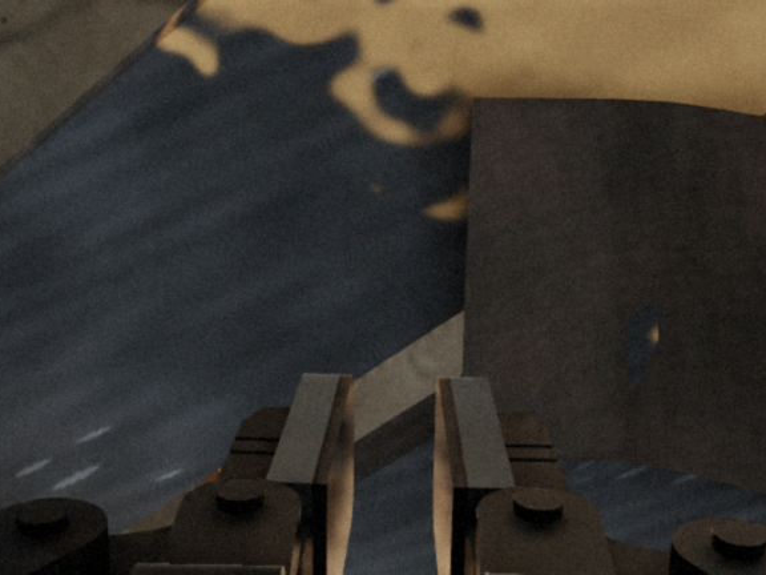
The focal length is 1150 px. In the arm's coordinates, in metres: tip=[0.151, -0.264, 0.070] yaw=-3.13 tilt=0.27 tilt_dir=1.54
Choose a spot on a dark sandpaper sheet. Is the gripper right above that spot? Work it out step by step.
Dark sandpaper sheet: at (756, 238)
Going straight down, the gripper lands at: (408, 152)
Offset right in the picture ≈ 0.072 m
Offset up in the picture ≈ -0.017 m
Picture right, in the arm's axes = (cos(yaw), sin(yaw)) = (cos(-3.13), sin(-3.13)) = (-1.000, -0.012)
Picture up, in the arm's axes = (-sin(yaw), cos(yaw)) = (0.012, -1.000)
Move = offset right × picture right + offset up × picture up = 0.072 × (-1.000, -0.012) + (-0.017) × (0.012, -1.000) = (-0.072, 0.016) m
Goal = tip + move = (0.151, -0.264) + (-0.072, 0.016) = (0.079, -0.248) m
Length of the move = √((-0.072)² + 0.016²) = 0.074 m
Lined up (within 0.02 m)? 0.074 ≥ 0.02, so no
